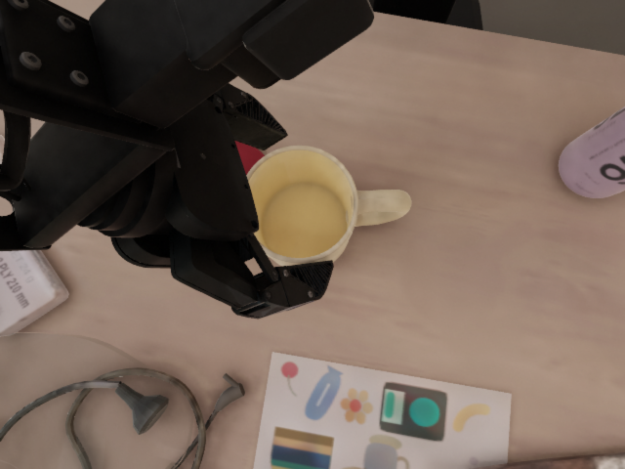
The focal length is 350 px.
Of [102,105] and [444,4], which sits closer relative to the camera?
[102,105]

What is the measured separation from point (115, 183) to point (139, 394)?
0.252m

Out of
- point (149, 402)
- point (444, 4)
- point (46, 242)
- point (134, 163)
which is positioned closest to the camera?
point (134, 163)

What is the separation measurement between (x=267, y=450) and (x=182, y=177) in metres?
0.269

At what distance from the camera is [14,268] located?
0.336 m

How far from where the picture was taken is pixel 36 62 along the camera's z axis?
86 millimetres

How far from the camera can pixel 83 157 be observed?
128 millimetres

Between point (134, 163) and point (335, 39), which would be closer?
point (335, 39)

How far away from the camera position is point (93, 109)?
99mm

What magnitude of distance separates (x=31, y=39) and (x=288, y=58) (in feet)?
0.211

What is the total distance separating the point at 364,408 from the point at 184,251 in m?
0.236

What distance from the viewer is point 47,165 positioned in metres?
0.141

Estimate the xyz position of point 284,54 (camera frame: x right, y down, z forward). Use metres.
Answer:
(-0.007, -0.046, 0.090)

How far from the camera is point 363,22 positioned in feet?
0.293

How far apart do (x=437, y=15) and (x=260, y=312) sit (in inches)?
27.39

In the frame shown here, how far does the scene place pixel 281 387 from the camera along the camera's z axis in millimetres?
322

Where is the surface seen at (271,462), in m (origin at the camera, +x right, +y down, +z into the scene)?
(-0.035, 0.200, 0.310)

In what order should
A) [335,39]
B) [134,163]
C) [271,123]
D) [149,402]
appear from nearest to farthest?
[335,39] < [134,163] < [271,123] < [149,402]

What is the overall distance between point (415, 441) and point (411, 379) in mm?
51

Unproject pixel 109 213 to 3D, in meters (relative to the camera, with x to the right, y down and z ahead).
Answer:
(-0.082, -0.008, 0.143)

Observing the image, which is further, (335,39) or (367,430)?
(367,430)

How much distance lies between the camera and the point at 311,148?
0.276 meters

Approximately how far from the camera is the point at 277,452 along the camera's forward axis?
311 millimetres
